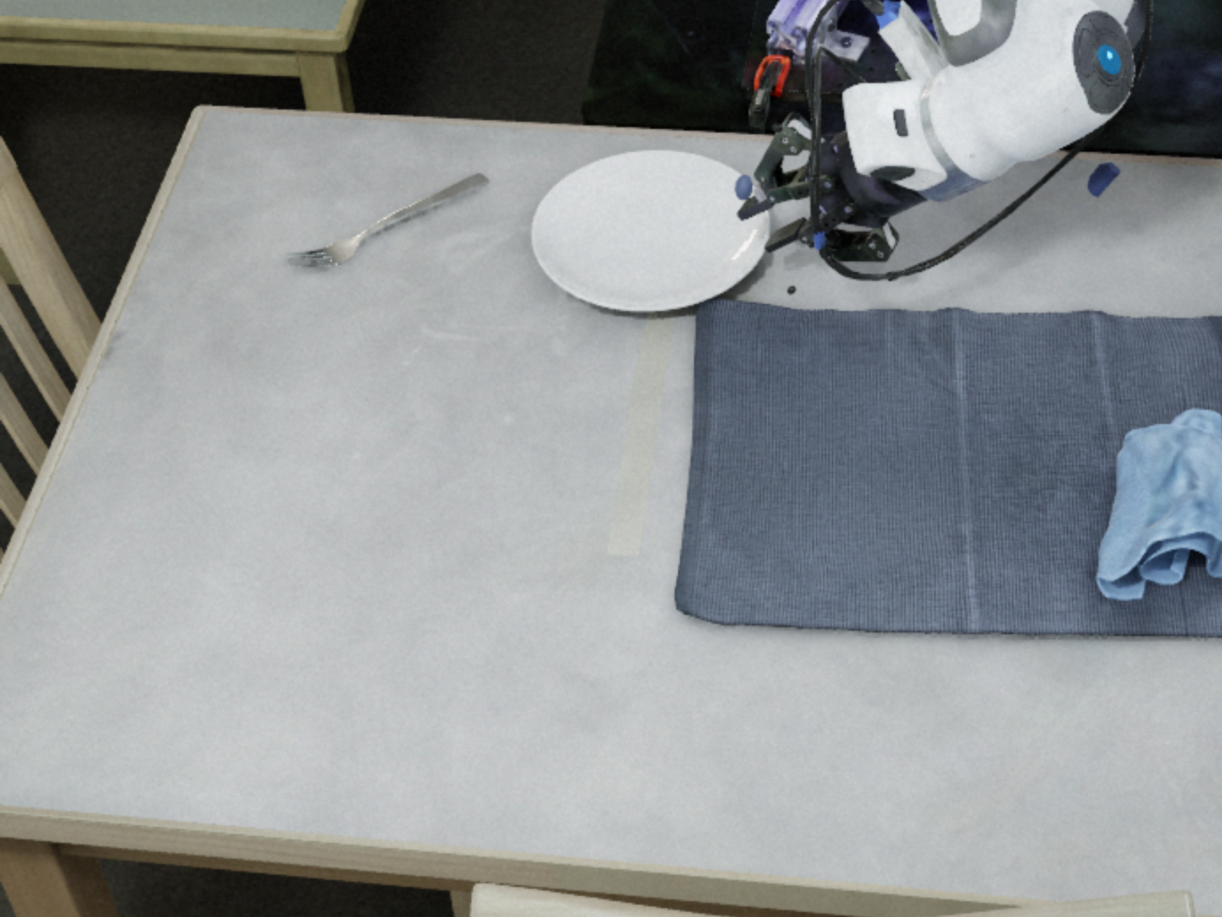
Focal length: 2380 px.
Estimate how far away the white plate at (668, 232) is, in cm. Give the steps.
True size ≈ 19.6 cm
Edge pixels: (531, 230), (769, 230)
Size in pixels = 769 - 531 = 238 px
Distance from the camera = focal length · true size / size in pixels = 2380 · 19.6 / 238 = 196.0 cm
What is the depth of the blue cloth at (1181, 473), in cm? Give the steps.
True size ≈ 13.0 cm
Edge pixels: (1174, 582), (1186, 411)
Size in pixels = √((1186 - 1174)² + (582 - 411)²) = 171 px
Distance from the camera = focal length · true size / size in pixels = 2380 · 13.0 / 171 = 180.9 cm
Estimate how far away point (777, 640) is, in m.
1.689
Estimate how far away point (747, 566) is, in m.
1.732
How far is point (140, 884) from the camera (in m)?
2.465
